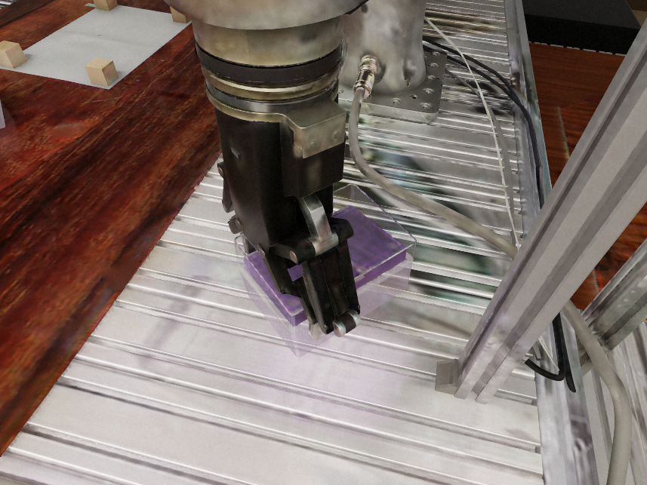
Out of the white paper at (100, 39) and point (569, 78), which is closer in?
The white paper at (100, 39).
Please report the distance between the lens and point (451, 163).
Roughly 58.6 centimeters.
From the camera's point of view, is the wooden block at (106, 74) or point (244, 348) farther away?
The wooden block at (106, 74).
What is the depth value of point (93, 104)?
Roughly 65.6 centimeters.
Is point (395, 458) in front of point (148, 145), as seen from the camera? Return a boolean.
True
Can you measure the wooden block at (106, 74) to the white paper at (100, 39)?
Roughly 17.3 centimeters.
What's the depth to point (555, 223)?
Roughly 21.7 centimeters.
